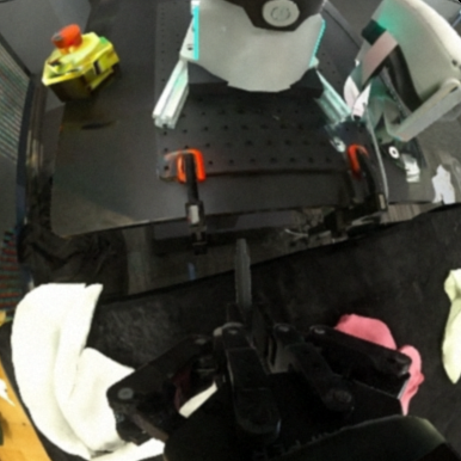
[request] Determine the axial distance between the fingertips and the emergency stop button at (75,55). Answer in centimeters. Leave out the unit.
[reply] 11.1
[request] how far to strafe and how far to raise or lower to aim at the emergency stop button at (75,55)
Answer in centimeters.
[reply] 20.4 to the left, then 30.1 up
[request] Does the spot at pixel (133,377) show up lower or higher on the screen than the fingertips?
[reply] lower
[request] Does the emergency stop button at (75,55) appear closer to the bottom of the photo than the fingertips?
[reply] no
